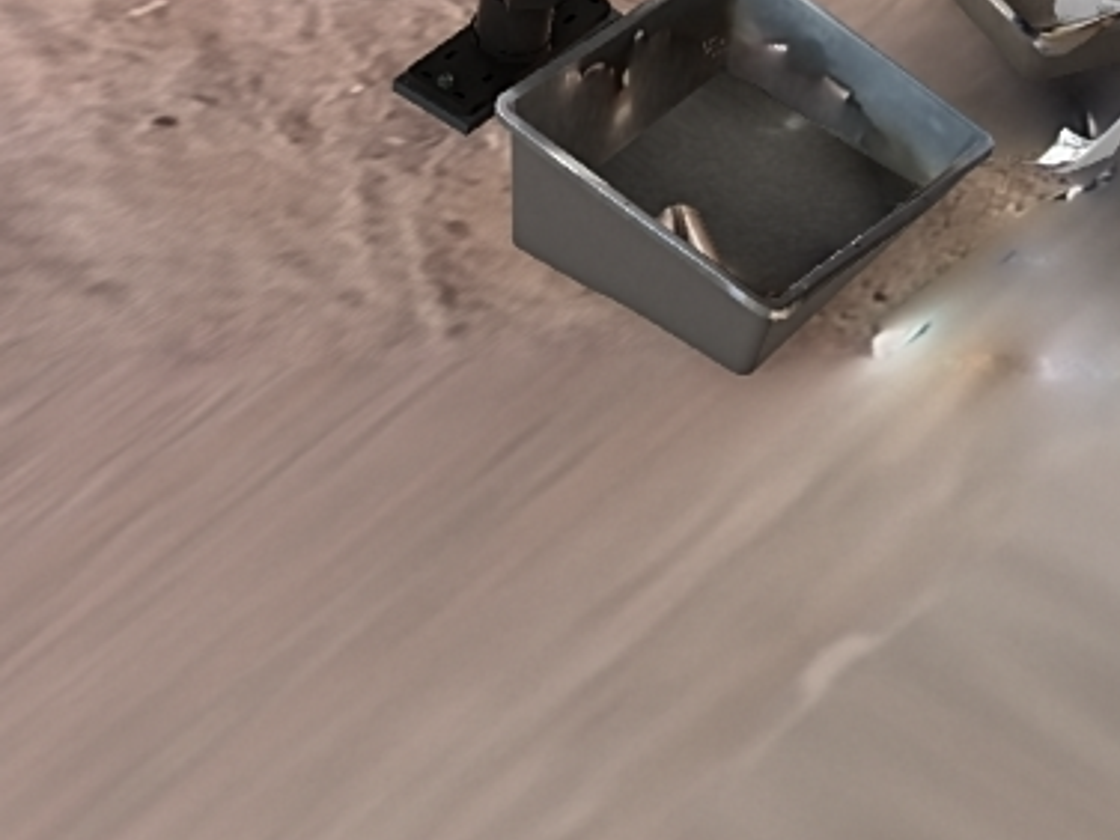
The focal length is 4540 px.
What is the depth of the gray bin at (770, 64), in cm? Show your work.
Real size ~ 29.0 cm
Edge pixels: (604, 29), (842, 287)
Size in pixels = sqrt((842 - 604)**2 + (287 - 29)**2) = 351 px
Depth = focal length * real size / size in pixels = 4540 * 29.0 / 351 = 375.1 cm
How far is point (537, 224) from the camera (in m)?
3.615
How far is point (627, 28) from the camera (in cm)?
369.8
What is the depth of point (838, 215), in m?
3.742
